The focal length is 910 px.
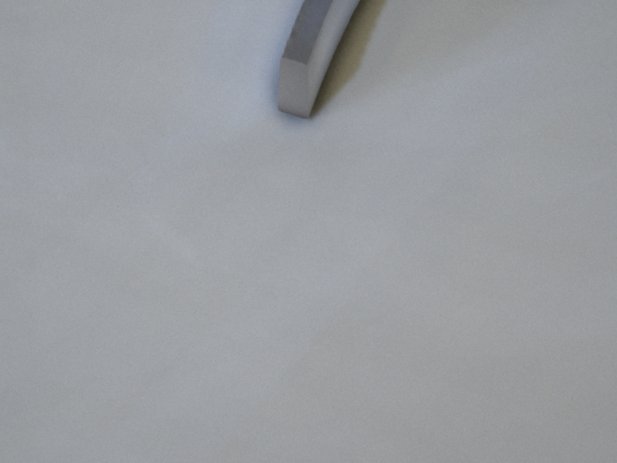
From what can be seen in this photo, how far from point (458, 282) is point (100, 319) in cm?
7.0

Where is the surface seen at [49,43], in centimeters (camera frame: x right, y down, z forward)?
(-5.6, -4.1, 19.5)

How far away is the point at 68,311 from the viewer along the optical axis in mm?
173

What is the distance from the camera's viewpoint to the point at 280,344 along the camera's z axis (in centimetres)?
17.2

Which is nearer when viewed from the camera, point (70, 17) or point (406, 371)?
point (406, 371)

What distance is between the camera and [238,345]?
172 millimetres

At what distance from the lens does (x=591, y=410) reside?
0.557ft

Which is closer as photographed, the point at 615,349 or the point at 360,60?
the point at 615,349

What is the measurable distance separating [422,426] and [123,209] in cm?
7.2

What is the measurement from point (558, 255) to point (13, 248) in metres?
0.108

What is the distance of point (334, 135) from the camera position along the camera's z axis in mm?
189

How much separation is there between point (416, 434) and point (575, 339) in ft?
0.119

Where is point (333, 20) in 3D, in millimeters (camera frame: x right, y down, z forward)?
(5, -42, 181)

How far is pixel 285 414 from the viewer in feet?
0.550

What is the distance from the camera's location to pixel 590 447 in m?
0.167

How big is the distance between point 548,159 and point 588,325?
0.036 meters

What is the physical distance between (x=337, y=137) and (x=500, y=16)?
0.048 m

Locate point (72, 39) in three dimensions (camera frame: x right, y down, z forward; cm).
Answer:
(-5.1, -4.2, 19.6)

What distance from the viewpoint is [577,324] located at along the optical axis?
0.176 m

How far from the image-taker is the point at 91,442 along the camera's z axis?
164 millimetres
